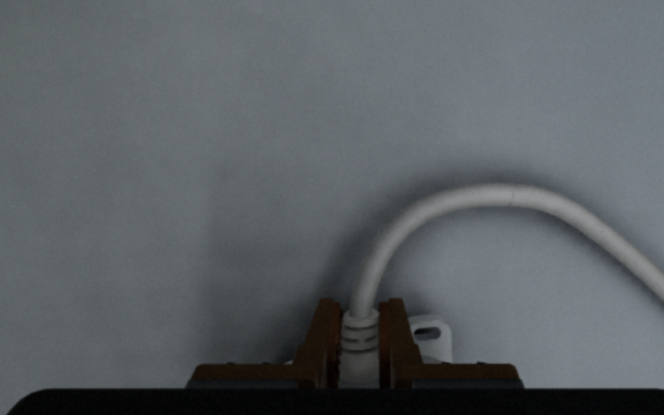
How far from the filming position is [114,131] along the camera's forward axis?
0.21m

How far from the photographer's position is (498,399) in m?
0.12

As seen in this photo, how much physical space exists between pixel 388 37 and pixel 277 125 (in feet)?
0.14

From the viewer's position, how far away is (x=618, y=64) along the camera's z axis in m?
0.21

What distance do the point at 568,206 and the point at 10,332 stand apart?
7.05 inches

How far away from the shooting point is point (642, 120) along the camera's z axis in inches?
8.53

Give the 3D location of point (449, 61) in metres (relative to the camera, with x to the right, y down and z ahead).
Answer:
(0.037, -0.045, 0.209)

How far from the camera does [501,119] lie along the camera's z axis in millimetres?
213

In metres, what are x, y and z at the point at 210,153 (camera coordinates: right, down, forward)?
(-0.037, -0.016, 0.209)

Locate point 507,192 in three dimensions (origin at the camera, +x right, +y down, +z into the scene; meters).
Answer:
(0.053, -0.004, 0.200)

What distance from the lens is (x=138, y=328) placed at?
0.22m

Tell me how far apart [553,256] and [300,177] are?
0.293 ft

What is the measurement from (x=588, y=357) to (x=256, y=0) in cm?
16.3

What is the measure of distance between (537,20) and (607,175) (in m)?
0.06

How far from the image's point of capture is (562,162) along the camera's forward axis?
0.713 ft

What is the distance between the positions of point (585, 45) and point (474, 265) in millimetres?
79

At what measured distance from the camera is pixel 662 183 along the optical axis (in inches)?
8.69

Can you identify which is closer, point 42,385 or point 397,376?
point 397,376

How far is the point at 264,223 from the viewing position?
0.702ft
